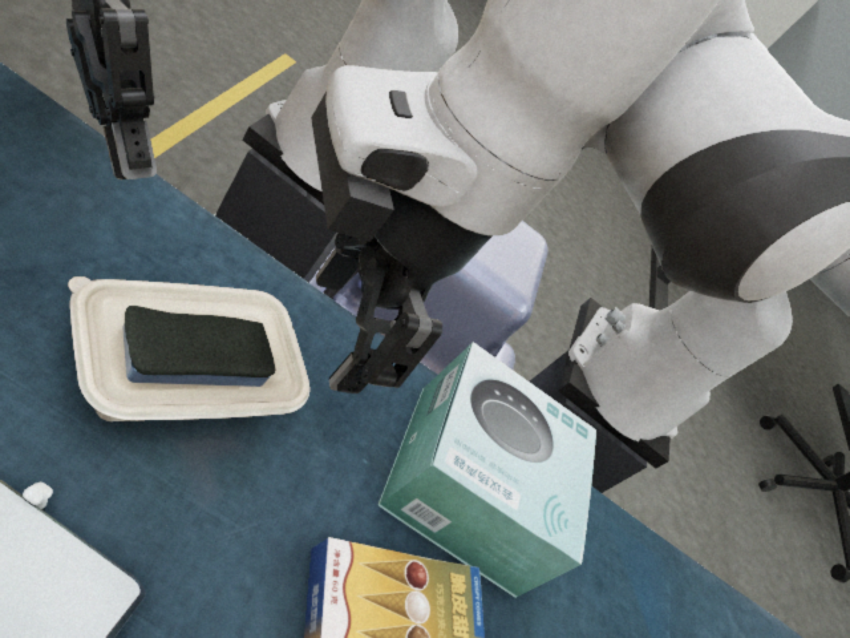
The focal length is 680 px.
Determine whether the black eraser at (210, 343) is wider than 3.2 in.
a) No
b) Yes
a
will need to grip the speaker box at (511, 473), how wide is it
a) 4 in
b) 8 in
b
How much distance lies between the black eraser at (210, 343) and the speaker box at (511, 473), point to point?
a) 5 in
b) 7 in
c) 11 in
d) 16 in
c
